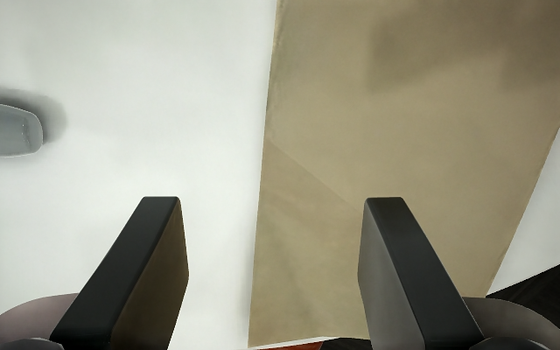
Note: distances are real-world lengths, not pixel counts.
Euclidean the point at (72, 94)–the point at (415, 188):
13.3 cm
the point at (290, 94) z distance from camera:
14.1 cm
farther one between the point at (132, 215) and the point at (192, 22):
the point at (192, 22)
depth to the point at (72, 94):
14.3 cm
